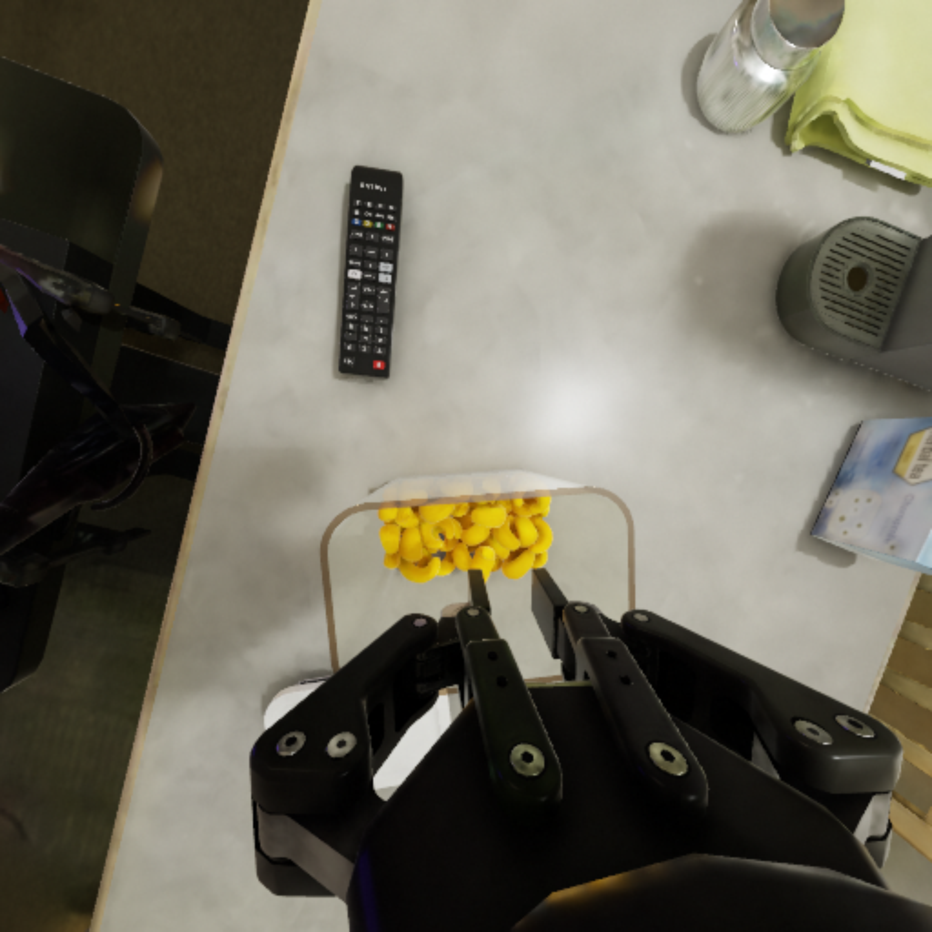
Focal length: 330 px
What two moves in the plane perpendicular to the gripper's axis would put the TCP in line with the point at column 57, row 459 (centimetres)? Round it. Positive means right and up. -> -38, 5
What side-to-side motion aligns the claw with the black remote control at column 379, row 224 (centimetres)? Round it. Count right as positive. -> -9
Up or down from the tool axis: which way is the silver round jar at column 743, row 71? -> up
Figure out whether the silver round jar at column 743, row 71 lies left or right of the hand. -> right
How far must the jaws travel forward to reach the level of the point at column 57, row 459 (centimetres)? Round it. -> 14
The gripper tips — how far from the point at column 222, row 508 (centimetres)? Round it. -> 28
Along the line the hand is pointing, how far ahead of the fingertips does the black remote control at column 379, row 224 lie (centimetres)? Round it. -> 13
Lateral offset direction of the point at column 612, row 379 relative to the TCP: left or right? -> right
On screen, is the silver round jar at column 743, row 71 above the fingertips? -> yes
